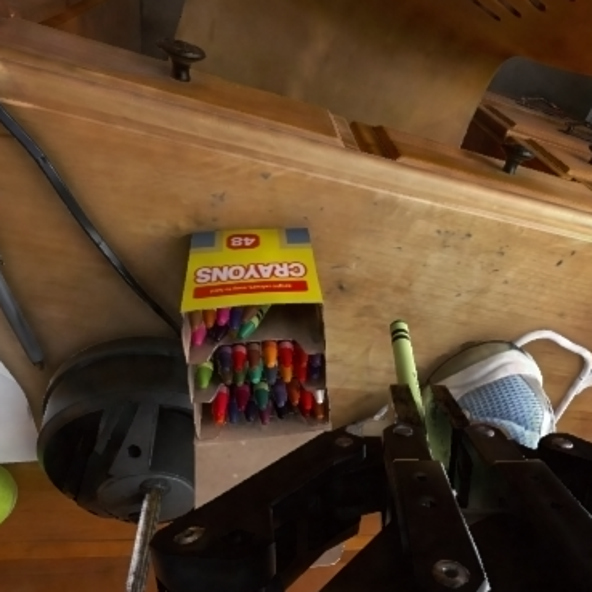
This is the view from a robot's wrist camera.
Is pixel (589,201) in front of the black desk lamp at (137,387), as seen from the camera? Answer in JSON.
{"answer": false}
Is pixel (251,191) in front of pixel (377,304), as seen from the camera? Answer in JSON.
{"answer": true}
Is pixel (563,291) in front of pixel (382,188), as seen from the camera? Answer in JSON.
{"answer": false}
Is pixel (565,575) in front of pixel (36,406), as seen from the camera? Answer in JSON.
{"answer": true}
Measure the straight-line distance from pixel (589,201) to the black desk lamp at (137,387). Give it in centimetres. Answer in JSON.
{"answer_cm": 40.3}
Estimate the true distance between pixel (377,304) and pixel (565,575). Give it in centimetres. Answer in JSON.
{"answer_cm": 29.4}
How far is pixel (251,191) from pixel (36,406)? Give it in centimetres. Answer in JSON.
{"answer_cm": 25.3}
